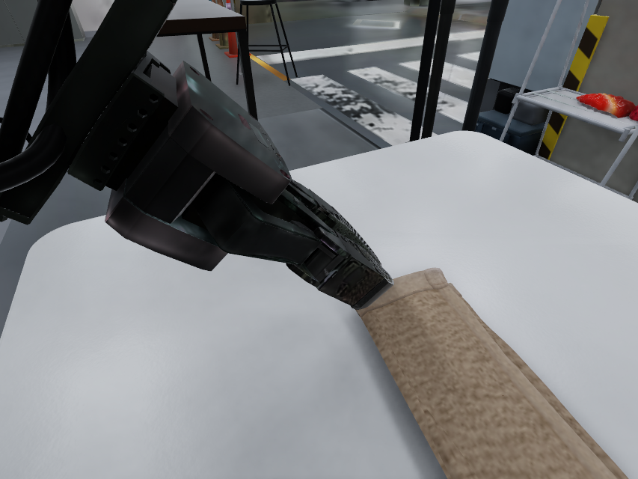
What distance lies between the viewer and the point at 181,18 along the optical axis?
1.067 meters

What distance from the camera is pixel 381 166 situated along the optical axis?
17.73 inches

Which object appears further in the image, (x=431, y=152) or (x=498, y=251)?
(x=431, y=152)

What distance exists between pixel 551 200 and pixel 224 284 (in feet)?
1.177

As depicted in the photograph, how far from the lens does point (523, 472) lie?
16.4 centimetres

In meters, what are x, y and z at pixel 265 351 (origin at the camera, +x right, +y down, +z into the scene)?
(-0.038, 0.079, 0.241)

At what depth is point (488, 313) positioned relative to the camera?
259 mm

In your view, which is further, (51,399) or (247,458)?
(51,399)

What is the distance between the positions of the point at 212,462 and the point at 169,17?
4.215ft

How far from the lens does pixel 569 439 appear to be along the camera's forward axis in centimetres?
17.4

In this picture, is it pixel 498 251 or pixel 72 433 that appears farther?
pixel 498 251

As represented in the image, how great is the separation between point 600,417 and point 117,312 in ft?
1.114

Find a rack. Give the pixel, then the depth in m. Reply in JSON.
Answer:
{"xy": [582, 112], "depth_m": 1.480}

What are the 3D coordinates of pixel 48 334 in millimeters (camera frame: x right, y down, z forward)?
(-204, 72, 260)

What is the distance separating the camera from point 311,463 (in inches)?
7.32

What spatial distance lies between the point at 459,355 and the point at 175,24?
1232 mm

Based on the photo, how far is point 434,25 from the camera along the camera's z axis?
1.540m

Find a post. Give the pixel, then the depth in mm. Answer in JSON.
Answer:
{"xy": [470, 123], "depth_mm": 1820}

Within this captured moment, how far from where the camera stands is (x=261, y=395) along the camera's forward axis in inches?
8.53
